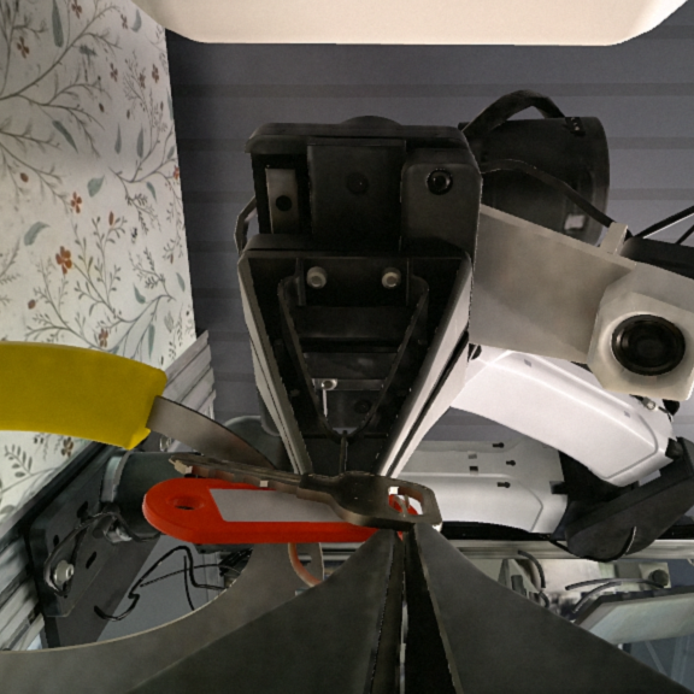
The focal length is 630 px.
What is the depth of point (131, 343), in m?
0.546
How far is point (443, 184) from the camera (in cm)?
17.1
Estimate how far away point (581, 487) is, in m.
0.447
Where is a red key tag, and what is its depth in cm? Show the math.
Location: (237, 505)
Edges: (147, 493), (442, 524)
Apparent size = √((442 − 147)² + (524 − 493)²) = 297 px
Physical size ≈ 4.9 cm
Depth = focal length × physical size / apparent size = 630 × 4.9 / 297 = 10.4 cm
